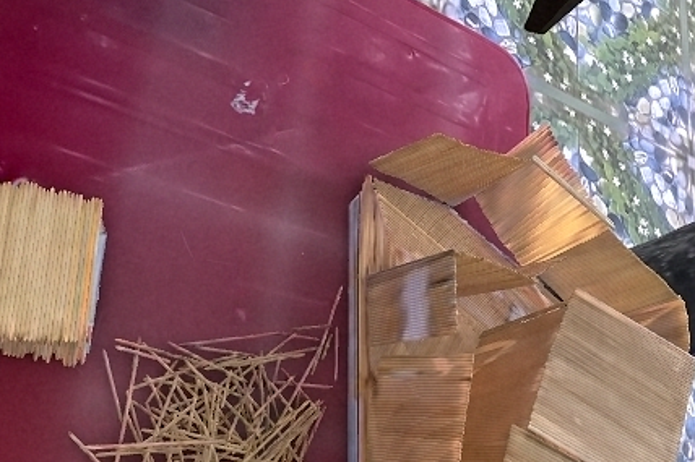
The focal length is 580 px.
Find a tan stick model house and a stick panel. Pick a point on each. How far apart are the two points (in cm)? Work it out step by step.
Tan stick model house: at (463, 346), depth ~ 36.0 cm
Stick panel: at (57, 256), depth ~ 26.3 cm
Difference in the image plane ~ 22.0 cm
Depth difference = 36.0 - 26.3 = 9.7 cm
Total distance = sqrt(difference in the image plane**2 + depth difference**2) = sqrt(22.0**2 + 9.7**2) = 24.0 cm
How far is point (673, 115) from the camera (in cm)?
145.6
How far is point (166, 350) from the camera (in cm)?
29.0
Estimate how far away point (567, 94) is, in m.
1.288
